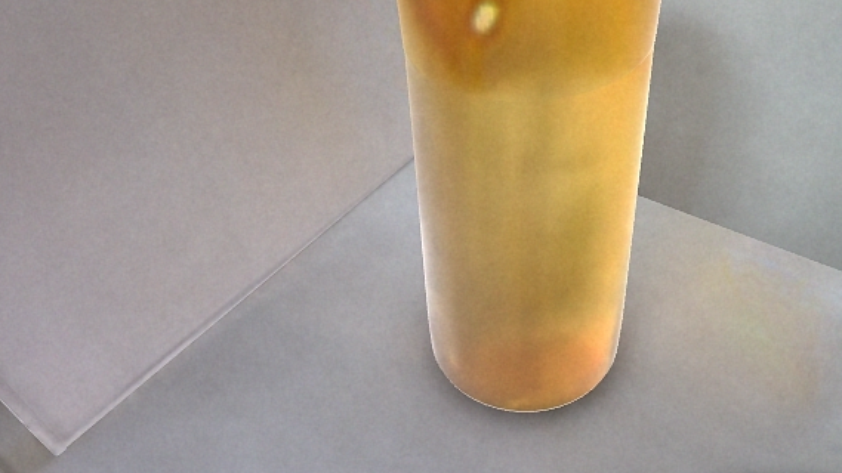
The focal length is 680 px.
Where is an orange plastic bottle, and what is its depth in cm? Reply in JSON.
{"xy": [546, 268], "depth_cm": 21.5}
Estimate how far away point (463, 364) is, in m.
0.264
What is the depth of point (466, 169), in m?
0.194
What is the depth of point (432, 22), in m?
0.167
